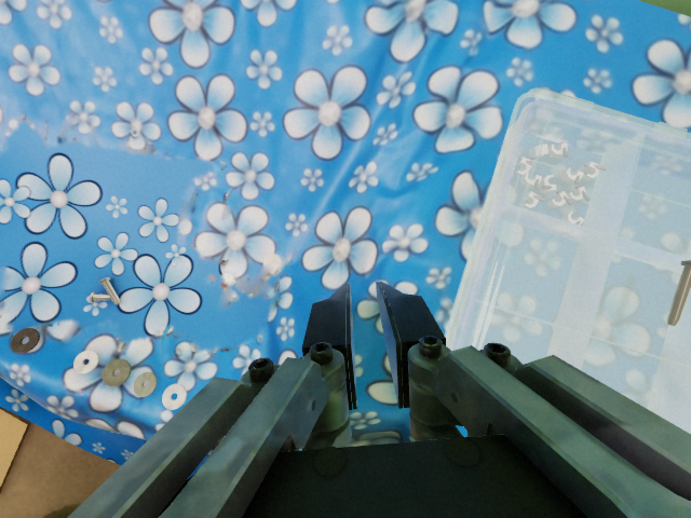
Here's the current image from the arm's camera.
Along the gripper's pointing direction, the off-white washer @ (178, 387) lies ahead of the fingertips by 6.1cm.
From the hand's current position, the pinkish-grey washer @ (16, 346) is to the left.
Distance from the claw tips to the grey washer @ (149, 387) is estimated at 19.6cm.
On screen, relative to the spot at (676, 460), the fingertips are higher.
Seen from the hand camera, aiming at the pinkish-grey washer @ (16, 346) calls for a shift down.
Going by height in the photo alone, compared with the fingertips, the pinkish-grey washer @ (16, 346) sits lower.
